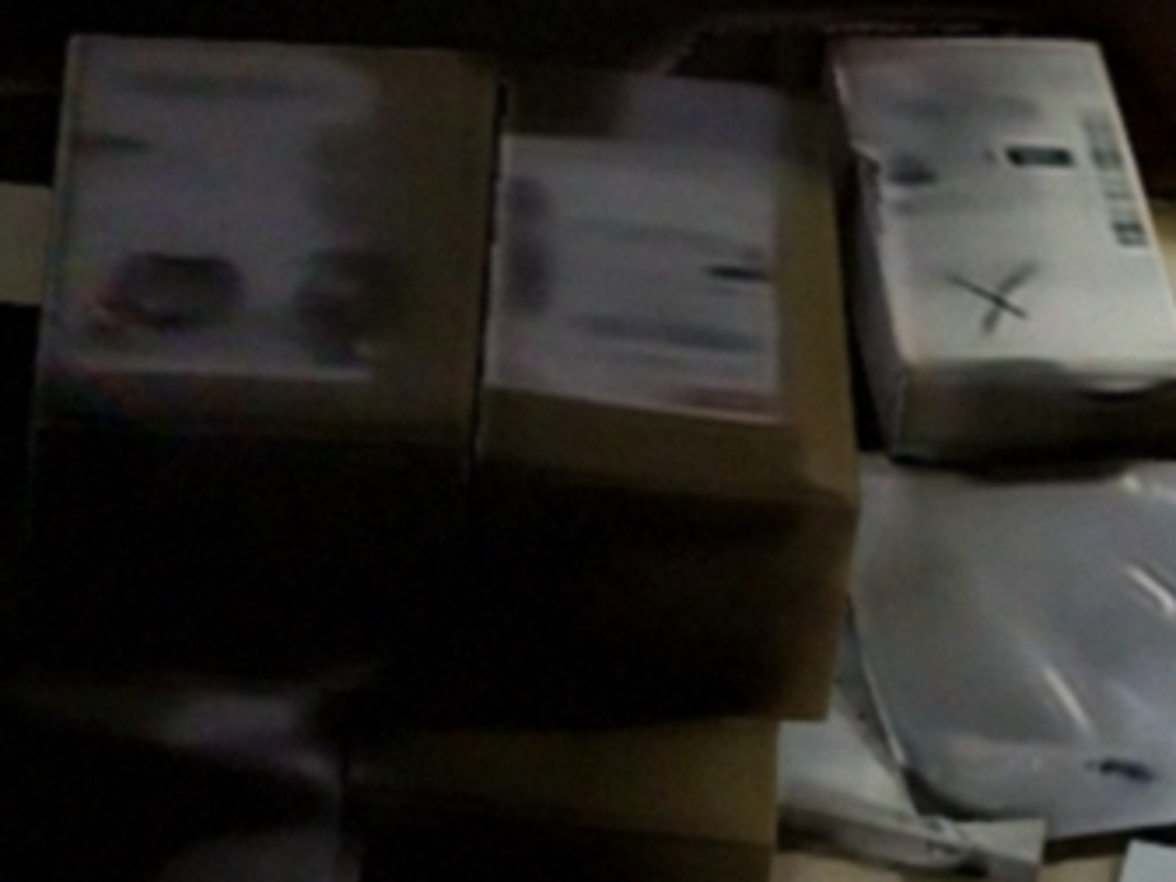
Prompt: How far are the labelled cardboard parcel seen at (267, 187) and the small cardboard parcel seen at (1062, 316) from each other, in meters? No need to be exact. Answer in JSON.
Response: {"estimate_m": 0.2}

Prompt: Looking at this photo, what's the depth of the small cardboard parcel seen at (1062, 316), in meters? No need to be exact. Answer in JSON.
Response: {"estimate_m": 1.6}

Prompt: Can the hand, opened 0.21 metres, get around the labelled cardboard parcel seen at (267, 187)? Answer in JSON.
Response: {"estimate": true}

